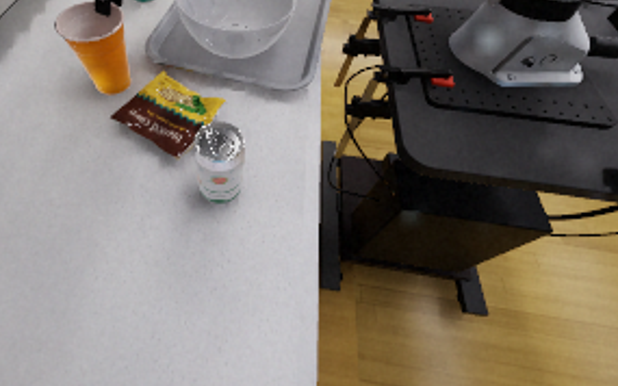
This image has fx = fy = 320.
> which of the point at [339, 29] and the corn chip bag at [170, 107] does the camera see from farther away
A: the point at [339, 29] B: the corn chip bag at [170, 107]
A
> Does the silver soda can at [226, 168] lie farther from the camera than the orange plastic cup at [96, 33]?
A: Yes B: No
B
> Tell which is farther away: the point at [512, 261] or the translucent plastic bowl at [239, 14].
A: the point at [512, 261] B: the translucent plastic bowl at [239, 14]
A
> Estimate the real-world distance between the point at [512, 261] and the corn chip bag at [170, 107].
A: 112.0 inches B: 57.7 inches
B
> Could you estimate how far the point at [608, 81] is from the camera?
A: 29.0 inches B: 50.2 inches
A
> Is the point at [142, 335] or is the point at [196, 196] the farther one from the camera?
A: the point at [196, 196] B: the point at [142, 335]
A
> Can you measure the translucent plastic bowl at [239, 14] to the silver soda can at [226, 168]?
A: 33.1 inches B: 7.8 inches C: 16.0 inches
C
